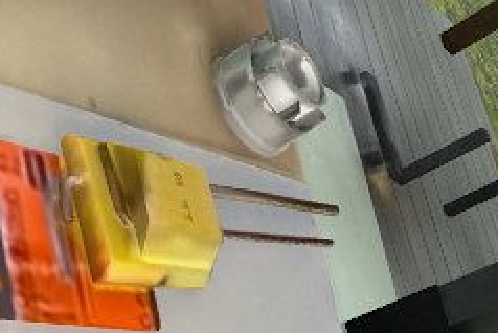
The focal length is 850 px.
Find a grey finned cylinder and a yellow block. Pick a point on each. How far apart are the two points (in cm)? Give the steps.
Grey finned cylinder: pixel (277, 109), depth ~ 36.3 cm
Yellow block: pixel (162, 243), depth ~ 26.7 cm
Offset across the image ~ 7.6 cm
Depth offset = 36.3 - 26.7 = 9.6 cm
Total distance = sqrt(offset across the image**2 + depth offset**2) = sqrt(7.6**2 + 9.6**2) = 12.2 cm
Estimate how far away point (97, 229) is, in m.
0.26
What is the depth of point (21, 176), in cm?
25.0
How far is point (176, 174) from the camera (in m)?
0.28
